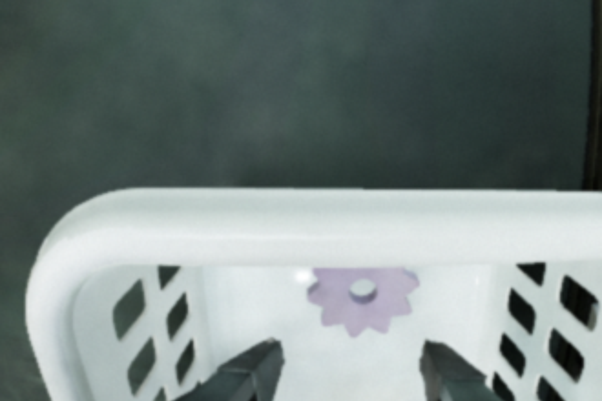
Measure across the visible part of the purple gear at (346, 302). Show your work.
Physical size ≈ 4.6 cm
Edges: (312, 304), (408, 301)
Size in pixels = √((408 − 312)² + (304 − 301)²) = 96 px
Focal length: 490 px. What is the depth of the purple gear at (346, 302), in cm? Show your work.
Distance = focal length × physical size / size in pixels = 490 × 4.6 / 96 = 23.5 cm
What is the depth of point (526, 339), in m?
0.206
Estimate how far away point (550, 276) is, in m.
0.188
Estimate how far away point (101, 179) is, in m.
0.210
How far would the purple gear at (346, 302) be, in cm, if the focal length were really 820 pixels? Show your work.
Distance = focal length × physical size / size in pixels = 820 × 4.6 / 96 = 39.3 cm
